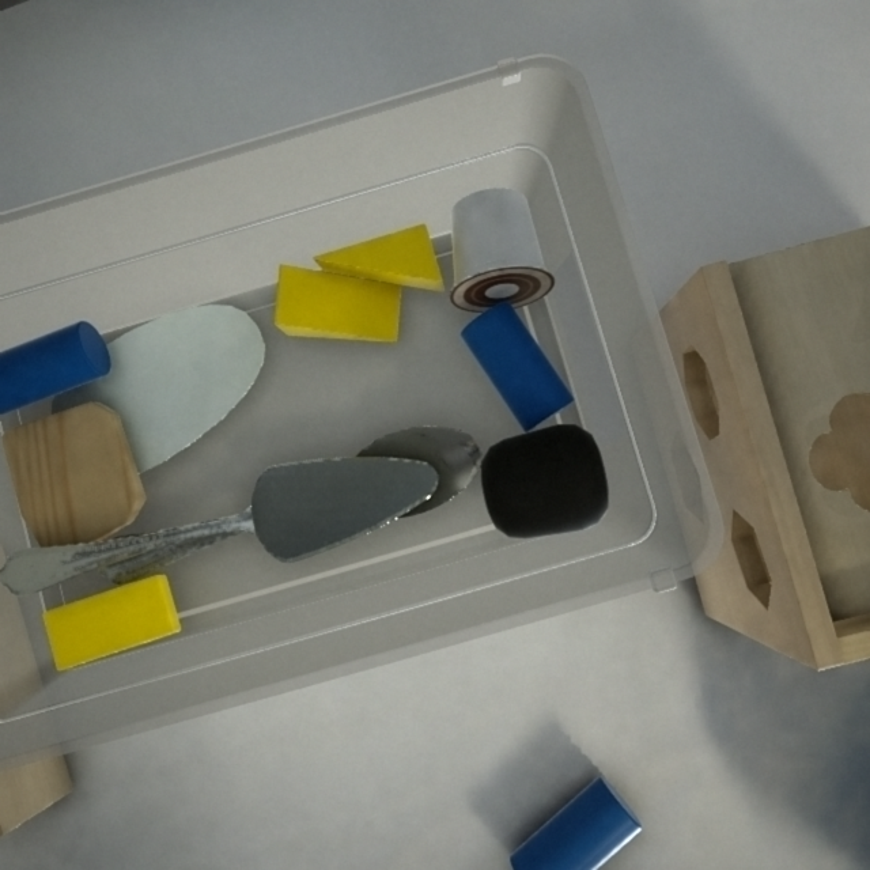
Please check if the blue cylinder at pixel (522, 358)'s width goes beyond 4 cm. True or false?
false
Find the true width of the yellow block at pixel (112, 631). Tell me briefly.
Somewhere near 2.9 cm.
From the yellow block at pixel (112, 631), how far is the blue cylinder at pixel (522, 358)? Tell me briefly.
Somewhere around 23.4 cm.
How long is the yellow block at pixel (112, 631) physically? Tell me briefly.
I'd guess 5.9 cm.
